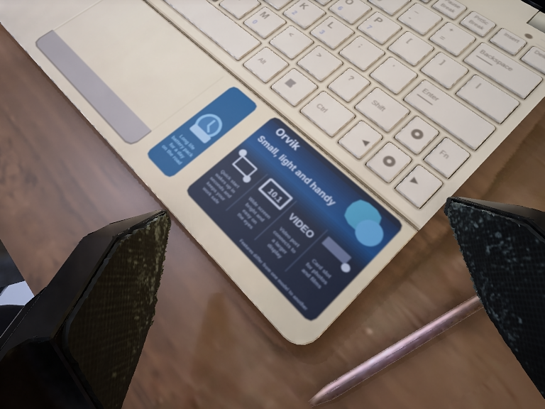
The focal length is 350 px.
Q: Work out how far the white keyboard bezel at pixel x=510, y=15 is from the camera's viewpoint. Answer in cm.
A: 15.4 centimeters
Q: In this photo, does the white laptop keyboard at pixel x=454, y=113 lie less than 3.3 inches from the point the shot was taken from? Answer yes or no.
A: no
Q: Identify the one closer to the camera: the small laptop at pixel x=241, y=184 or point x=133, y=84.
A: the small laptop at pixel x=241, y=184
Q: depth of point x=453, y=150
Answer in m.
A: 0.130 meters
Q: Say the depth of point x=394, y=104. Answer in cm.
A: 13.9 centimeters
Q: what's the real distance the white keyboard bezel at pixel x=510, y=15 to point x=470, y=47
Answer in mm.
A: 27 millimeters
